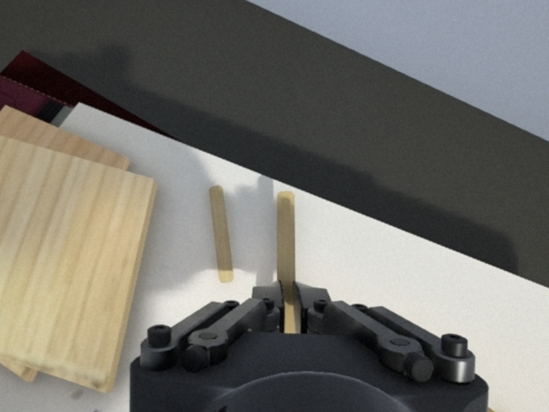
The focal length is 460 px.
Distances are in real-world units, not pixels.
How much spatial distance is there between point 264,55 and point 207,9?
216mm

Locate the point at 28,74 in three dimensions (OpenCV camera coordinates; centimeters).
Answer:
(-22.2, -11.9, 39.0)

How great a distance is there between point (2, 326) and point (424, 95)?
1.07m

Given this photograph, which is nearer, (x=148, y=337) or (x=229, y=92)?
(x=148, y=337)

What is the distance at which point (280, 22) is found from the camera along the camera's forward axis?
1178mm

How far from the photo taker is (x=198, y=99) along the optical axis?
3.609 ft

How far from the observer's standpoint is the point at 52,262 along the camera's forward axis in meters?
0.25

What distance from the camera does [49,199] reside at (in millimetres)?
262

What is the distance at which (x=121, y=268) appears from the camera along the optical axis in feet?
0.82

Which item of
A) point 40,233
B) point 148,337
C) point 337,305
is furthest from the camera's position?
point 40,233

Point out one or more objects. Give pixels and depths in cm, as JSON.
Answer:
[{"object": "short popsicle stick", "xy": [217, 208], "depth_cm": 28.0}, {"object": "wooden panel", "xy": [51, 287], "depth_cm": 24.7}]

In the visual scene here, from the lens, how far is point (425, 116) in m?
1.10

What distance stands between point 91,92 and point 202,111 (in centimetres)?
71.7

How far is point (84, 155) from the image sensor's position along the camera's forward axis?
0.28m

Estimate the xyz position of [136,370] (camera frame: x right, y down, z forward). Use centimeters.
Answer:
(-3.6, 4.2, 12.0)

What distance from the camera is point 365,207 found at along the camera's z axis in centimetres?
102.6

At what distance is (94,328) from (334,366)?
0.16m

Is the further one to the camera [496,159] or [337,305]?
[496,159]
